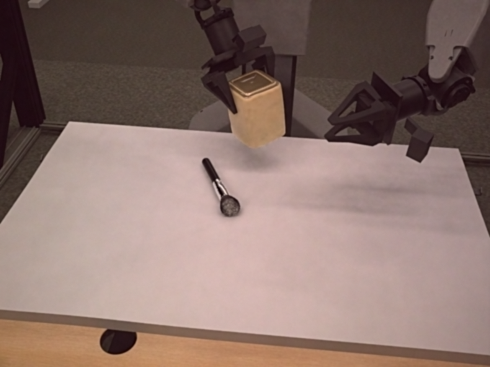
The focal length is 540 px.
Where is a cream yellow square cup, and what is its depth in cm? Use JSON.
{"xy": [267, 93], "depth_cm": 91.6}
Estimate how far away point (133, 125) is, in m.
2.326
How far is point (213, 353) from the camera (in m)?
0.729
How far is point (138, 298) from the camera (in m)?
0.773
